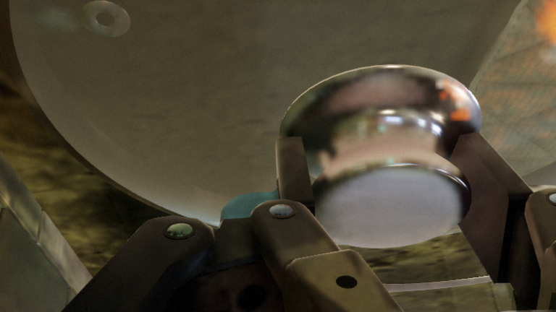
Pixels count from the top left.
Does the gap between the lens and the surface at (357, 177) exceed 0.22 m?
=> No.
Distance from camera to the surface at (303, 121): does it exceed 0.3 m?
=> No.
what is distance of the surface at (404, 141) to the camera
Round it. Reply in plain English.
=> Depth: 0.15 m.
